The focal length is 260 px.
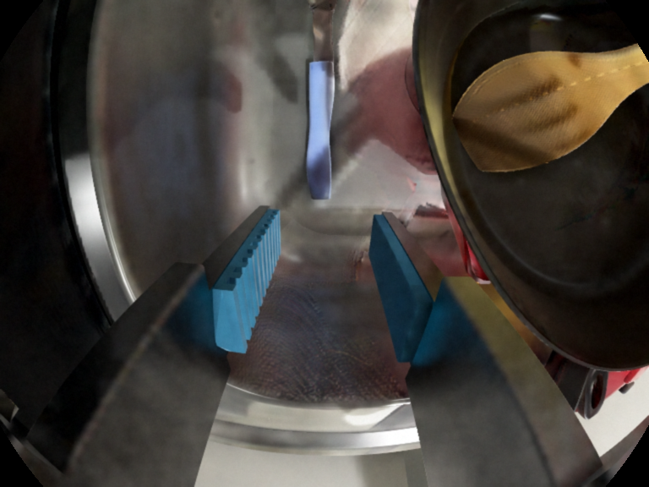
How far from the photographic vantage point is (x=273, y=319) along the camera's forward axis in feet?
0.512

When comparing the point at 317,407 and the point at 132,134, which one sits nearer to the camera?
the point at 132,134

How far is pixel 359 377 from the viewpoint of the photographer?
0.126m

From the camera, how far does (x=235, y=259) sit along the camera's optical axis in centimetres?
5.1

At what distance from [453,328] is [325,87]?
0.527ft

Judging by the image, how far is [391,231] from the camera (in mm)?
70

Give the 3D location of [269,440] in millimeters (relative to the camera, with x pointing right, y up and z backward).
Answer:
(-35, -127, -129)

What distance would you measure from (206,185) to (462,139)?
5.96 inches

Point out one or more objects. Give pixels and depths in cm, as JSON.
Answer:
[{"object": "blue handled utensil", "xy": [321, 59], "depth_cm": 14.1}, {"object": "wooden spoon", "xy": [537, 117], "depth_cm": 8.1}]

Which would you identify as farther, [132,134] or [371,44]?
[371,44]

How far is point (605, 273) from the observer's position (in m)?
0.085

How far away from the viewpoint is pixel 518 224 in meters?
0.111

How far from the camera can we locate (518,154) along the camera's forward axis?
96 mm

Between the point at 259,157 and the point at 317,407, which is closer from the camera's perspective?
the point at 317,407

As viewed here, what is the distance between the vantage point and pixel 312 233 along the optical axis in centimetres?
19.7

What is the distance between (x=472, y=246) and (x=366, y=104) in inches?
5.36

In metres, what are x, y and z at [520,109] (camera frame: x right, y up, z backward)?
(0.095, 0.065, -0.087)
